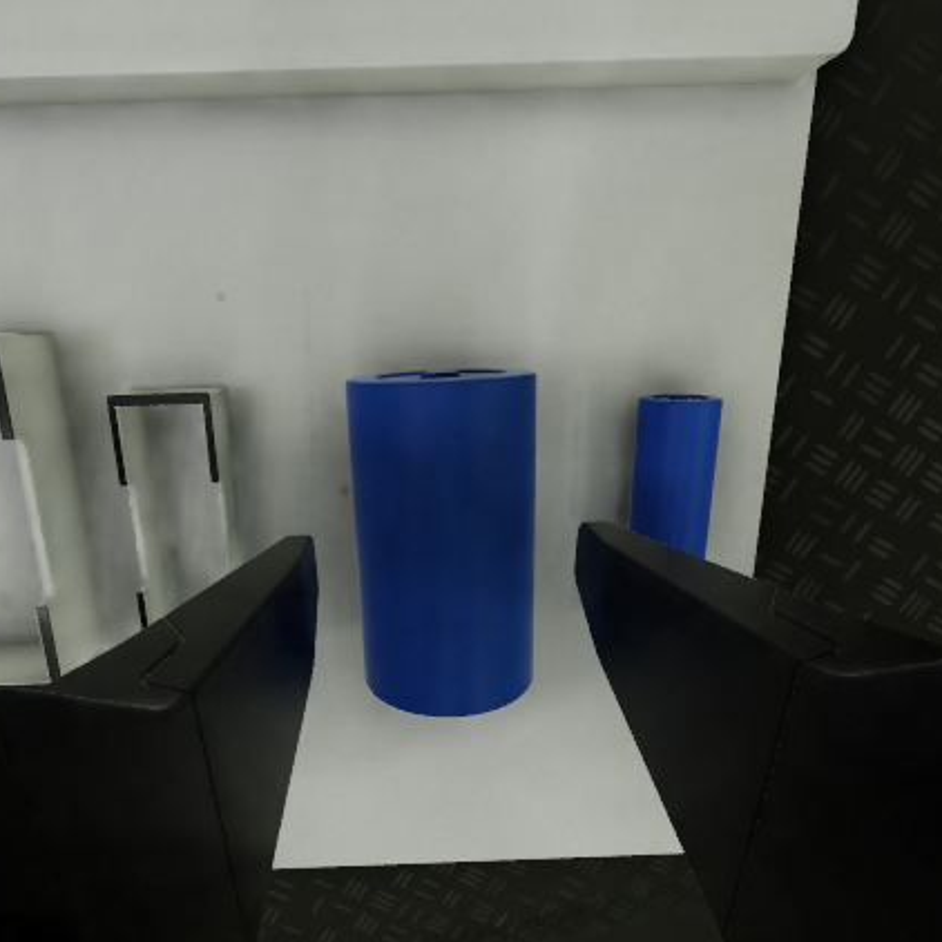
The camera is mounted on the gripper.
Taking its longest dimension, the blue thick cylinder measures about 60 millimetres.
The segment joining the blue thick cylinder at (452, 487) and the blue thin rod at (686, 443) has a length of 48 millimetres.
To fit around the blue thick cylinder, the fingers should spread 32 millimetres.
